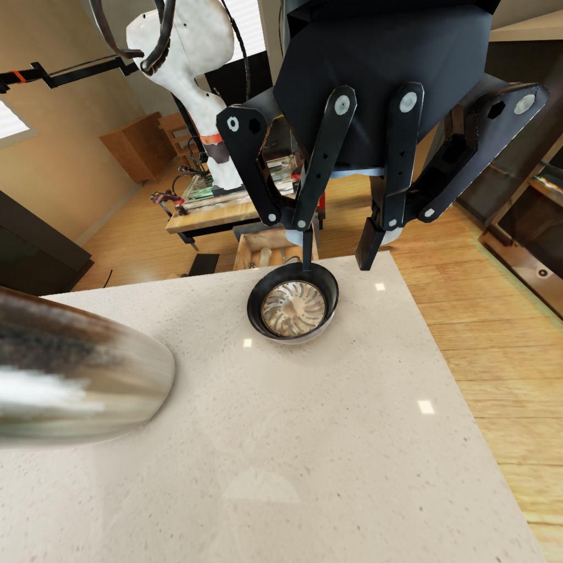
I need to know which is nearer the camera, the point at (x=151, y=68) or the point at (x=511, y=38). the point at (x=151, y=68)
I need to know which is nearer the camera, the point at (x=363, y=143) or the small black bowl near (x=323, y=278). the point at (x=363, y=143)
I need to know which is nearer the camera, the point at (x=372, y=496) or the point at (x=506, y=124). the point at (x=506, y=124)
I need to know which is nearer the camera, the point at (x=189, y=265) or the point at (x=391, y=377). the point at (x=391, y=377)
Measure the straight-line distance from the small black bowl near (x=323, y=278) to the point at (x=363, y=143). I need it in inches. roughly 4.7 inches
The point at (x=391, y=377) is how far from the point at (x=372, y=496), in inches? roughly 2.8 inches
